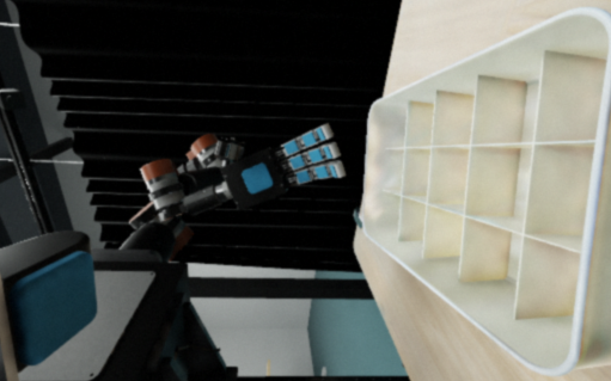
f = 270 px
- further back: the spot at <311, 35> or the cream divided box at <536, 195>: spot at <311, 35>
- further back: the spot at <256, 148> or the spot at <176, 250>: spot at <256, 148>
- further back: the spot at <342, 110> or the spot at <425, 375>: spot at <342, 110>
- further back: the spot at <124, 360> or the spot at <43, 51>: spot at <43, 51>
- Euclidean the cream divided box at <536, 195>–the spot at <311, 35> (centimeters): 140.8
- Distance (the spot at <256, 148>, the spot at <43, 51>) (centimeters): 125.4
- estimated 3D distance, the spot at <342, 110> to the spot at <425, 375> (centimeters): 151.7
